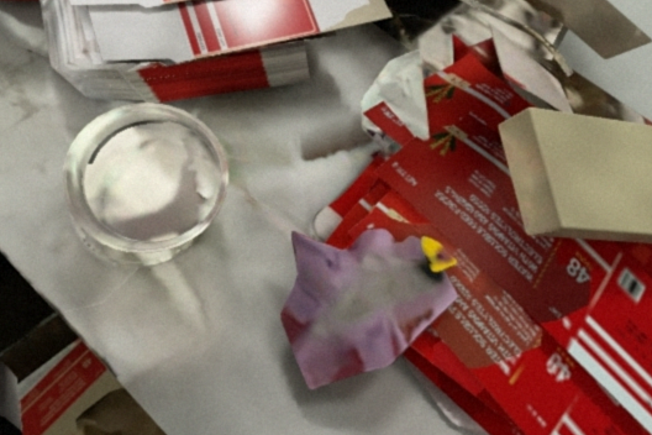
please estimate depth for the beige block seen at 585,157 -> 11.3 inches
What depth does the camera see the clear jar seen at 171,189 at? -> 10.1 inches
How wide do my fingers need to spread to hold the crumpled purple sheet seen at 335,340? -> 4.6 inches
